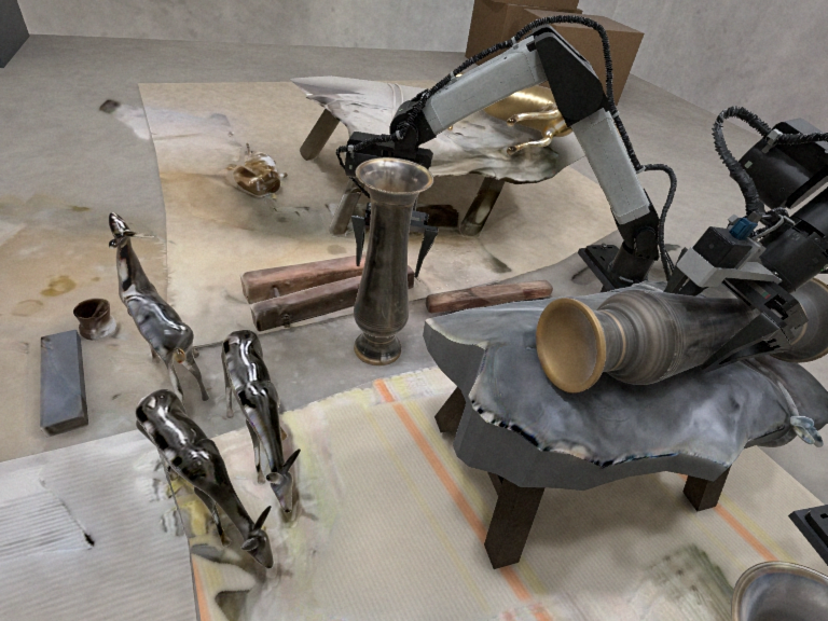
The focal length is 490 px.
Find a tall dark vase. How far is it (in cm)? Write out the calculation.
Location: (652, 327)
Edges: (644, 290), (654, 382)
Apparent size = √((654 − 644)² + (382 − 290)²) = 93 px
Actual size ≈ 8.8 cm
Depth = focal length × actual size ÷ apparent size = 490 × 8.8 ÷ 93 = 46.4 cm
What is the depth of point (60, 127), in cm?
140.5
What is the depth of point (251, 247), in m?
1.065
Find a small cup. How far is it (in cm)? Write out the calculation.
Location: (90, 313)
Edges: (88, 298), (101, 338)
Apparent size = √((101 − 88)² + (338 − 298)²) = 42 px
Actual size ≈ 7.1 cm
Depth = focal length × actual size ÷ apparent size = 490 × 7.1 ÷ 42 = 82.8 cm
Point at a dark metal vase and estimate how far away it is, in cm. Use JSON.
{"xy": [387, 204], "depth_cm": 66.0}
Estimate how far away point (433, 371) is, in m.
0.857
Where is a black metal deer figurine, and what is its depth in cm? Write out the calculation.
Location: (176, 439)
Edges: (140, 400), (272, 555)
Apparent size = √((272 − 140)² + (555 − 400)²) = 204 px
Actual size ≈ 23.3 cm
Depth = focal length × actual size ÷ apparent size = 490 × 23.3 ÷ 204 = 56.0 cm
